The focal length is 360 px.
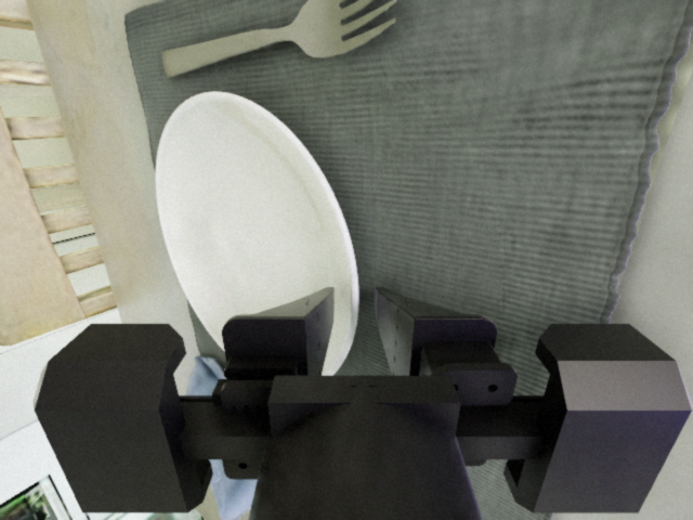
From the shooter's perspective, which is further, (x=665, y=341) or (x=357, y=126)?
(x=357, y=126)

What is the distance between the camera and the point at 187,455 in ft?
0.365

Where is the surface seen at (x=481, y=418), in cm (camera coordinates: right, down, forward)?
(4.3, 5.0, 11.4)

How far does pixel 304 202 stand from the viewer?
7.90 inches

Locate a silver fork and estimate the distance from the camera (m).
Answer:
(326, 17), 0.166 m

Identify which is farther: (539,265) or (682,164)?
(539,265)

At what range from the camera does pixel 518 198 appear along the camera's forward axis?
0.142 meters

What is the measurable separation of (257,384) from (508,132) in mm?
127

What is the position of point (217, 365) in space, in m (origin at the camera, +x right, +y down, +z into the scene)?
(-0.128, 0.104, 0.356)

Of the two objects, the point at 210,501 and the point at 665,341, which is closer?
the point at 665,341

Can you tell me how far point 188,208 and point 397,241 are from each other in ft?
0.584

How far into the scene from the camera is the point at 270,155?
0.204m

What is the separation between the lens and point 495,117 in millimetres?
138

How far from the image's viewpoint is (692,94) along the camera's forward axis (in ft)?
0.349

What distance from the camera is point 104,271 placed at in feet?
5.377

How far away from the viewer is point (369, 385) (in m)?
0.095

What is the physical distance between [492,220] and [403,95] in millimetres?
66

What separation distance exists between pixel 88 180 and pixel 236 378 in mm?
437
